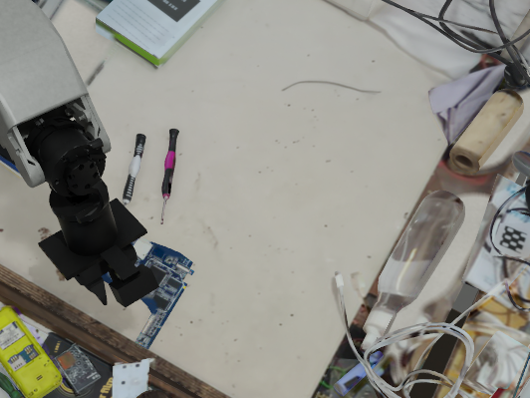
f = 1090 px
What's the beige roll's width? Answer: about 5 centimeters
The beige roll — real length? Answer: about 13 centimeters
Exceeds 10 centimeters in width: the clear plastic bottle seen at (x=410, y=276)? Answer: no
